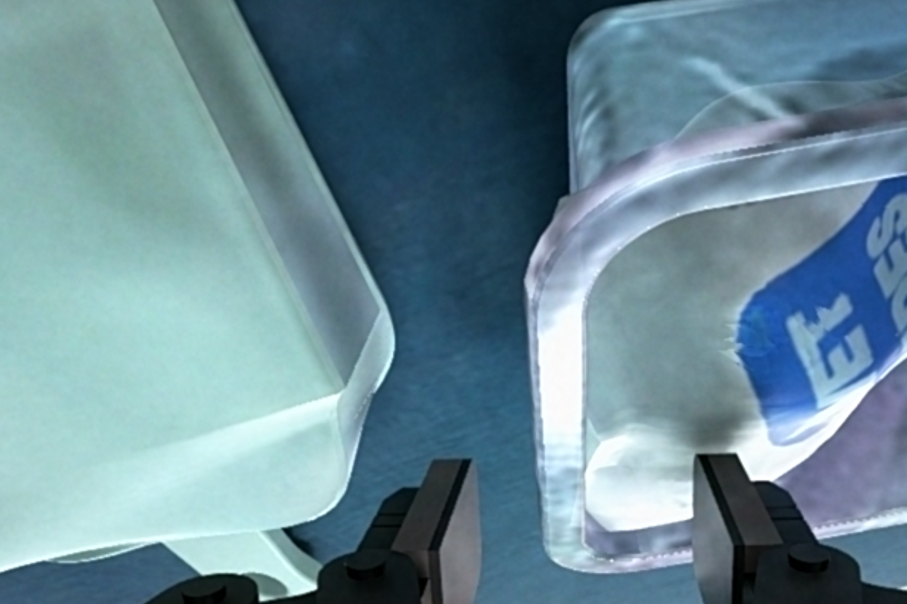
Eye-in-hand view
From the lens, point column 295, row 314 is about 152 mm away.
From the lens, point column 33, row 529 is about 186 mm away.
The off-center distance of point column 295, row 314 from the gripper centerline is 49 mm left.
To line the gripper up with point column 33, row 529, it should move 112 mm left and 16 mm down.
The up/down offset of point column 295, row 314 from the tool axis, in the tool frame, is 33 mm up.
